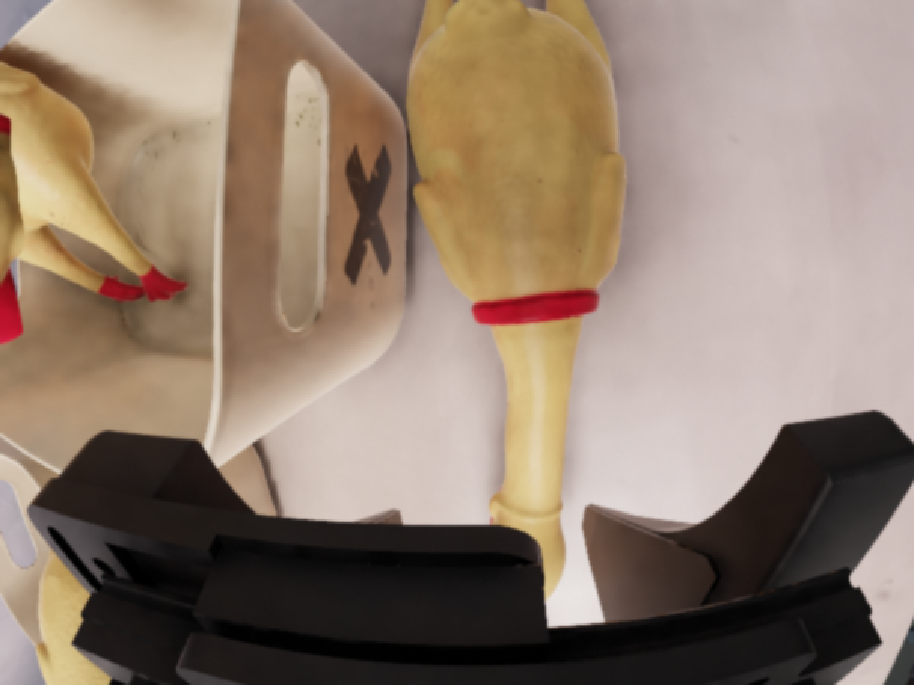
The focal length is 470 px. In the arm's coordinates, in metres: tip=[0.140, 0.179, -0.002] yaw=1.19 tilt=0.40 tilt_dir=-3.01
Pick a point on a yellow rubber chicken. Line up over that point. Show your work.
Yellow rubber chicken: pixel (474, 113)
Where the gripper would land: (511, 469)
Gap right in the image ≈ -0.004 m
Gap up in the image ≈ 0.134 m
Image right, in the arm's axes = (cos(yaw), sin(yaw)) = (cos(1.19), sin(1.19)) = (0.372, 0.928)
Image up, in the arm's axes = (-sin(yaw), cos(yaw)) = (-0.928, 0.372)
Move = gap right * image right + gap up * image up = -0.004 * (0.372, 0.928) + 0.134 * (-0.928, 0.372) = (-0.126, 0.046) m
Goal = tip + move = (0.140, 0.179) + (-0.126, 0.046) = (0.014, 0.225) m
Length of the move = sqrt((-0.126)^2 + 0.046^2) = 0.134 m
Lined up already (within 0.02 m)? 0.134 >= 0.02, so no
